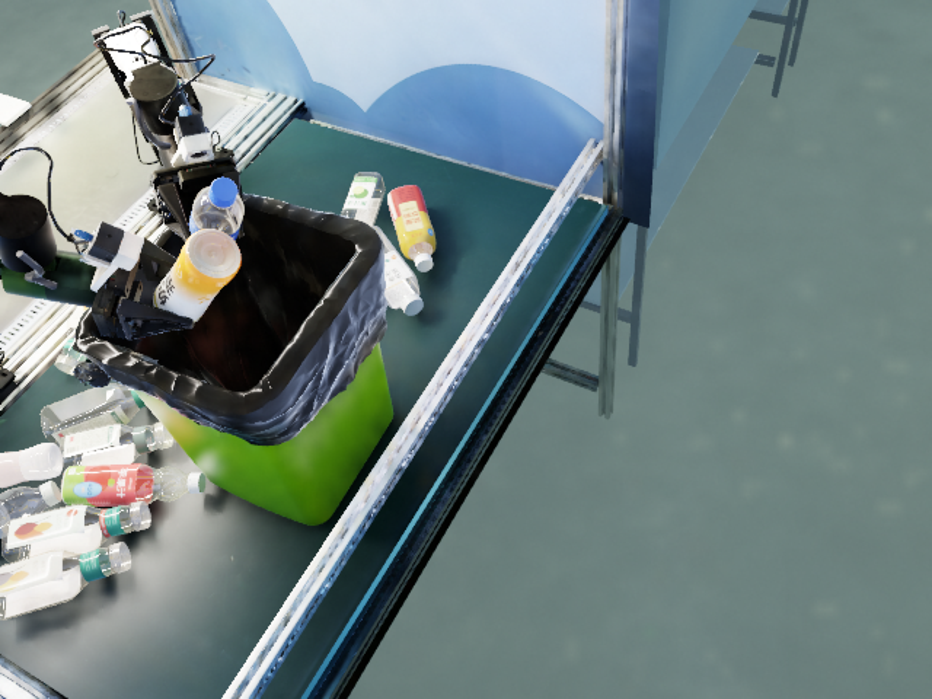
Q: How wide does the yellow red plastic bottle at (402, 207) measure in centimetres? Return JSON.
A: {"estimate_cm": 6.4}
Q: Could you tell me how far apart the plastic bottle at (41, 587) and the milk tea plastic bottle at (207, 267) really are in centimetres? Return JSON.
A: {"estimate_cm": 58.9}
Q: Tell me the width of the milk tea plastic bottle at (207, 267) in the real world. Answer in centimetres. Return JSON.
A: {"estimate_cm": 5.4}
